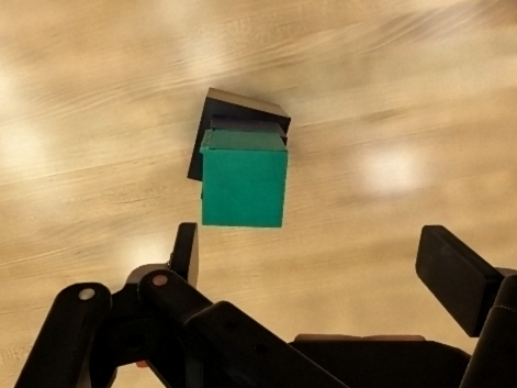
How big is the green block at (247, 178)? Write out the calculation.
Real span ≈ 4.3 cm
Edge pixels: (203, 177), (285, 179)
Span in pixels = sqrt((285 - 203)^2 + (179 - 177)^2) = 82 px
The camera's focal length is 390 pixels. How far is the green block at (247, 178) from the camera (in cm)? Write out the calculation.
Depth = focal length * real span / span in pixels = 390 * 4.3 / 82 = 20.5 cm
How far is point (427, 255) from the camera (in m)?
0.146
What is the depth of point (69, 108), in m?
0.364
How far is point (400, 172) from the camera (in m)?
0.373
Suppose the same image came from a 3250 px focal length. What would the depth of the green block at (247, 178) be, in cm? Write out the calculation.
Depth = focal length * real span / span in pixels = 3250 * 4.3 / 82 = 170.4 cm
